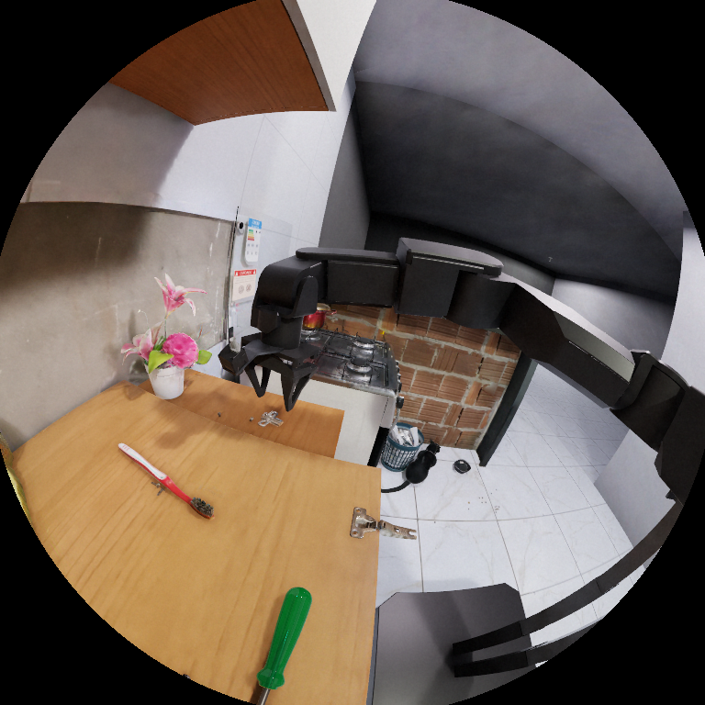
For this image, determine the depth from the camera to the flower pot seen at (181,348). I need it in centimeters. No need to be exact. 37 cm
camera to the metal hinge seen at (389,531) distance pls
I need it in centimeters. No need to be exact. 23 cm
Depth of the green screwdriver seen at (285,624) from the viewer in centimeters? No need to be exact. 10 cm
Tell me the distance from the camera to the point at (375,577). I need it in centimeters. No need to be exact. 18 cm
